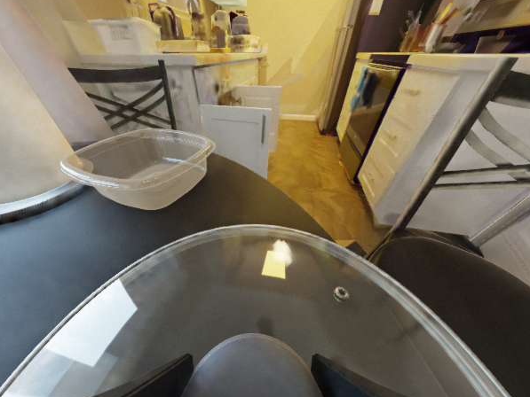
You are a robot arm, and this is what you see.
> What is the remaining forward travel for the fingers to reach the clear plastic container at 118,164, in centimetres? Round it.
Around 24 cm forward.
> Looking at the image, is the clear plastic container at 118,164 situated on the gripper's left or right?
Easy: left.
